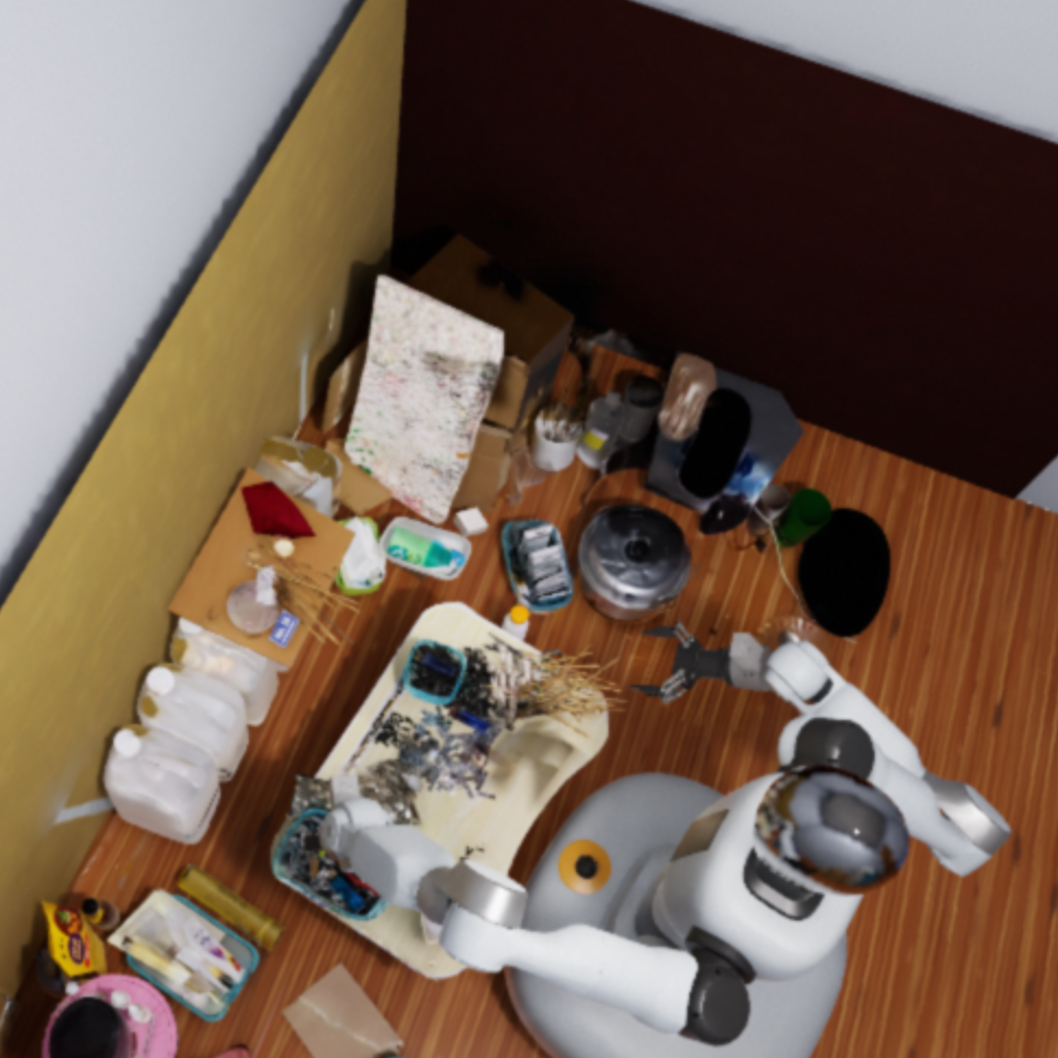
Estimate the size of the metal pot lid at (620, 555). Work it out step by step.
Real span ≈ 23.8 cm
Edges: (580, 555), (691, 555)
Span in the image = 691 - 580 = 111 px
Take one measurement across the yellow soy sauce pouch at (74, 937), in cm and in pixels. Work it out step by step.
Real span ≈ 12.0 cm
Edges: (69, 907), (80, 974)
Span in the image = √((80 - 69)² + (974 - 907)²) = 68 px
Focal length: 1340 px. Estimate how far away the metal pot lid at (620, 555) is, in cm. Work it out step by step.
Depth = focal length × real span / span in the image = 1340 × 23.8 / 111 = 287.3 cm
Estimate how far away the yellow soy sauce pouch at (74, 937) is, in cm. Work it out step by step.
Depth = focal length × real span / span in the image = 1340 × 12.0 / 68 = 236.5 cm
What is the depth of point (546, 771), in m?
2.50
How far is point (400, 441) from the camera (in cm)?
293.8
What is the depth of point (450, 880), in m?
1.73
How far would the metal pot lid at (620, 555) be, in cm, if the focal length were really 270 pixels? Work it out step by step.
Depth = focal length × real span / span in the image = 270 × 23.8 / 111 = 57.9 cm
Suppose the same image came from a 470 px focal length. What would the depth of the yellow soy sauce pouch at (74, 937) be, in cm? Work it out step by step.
Depth = focal length × real span / span in the image = 470 × 12.0 / 68 = 82.9 cm
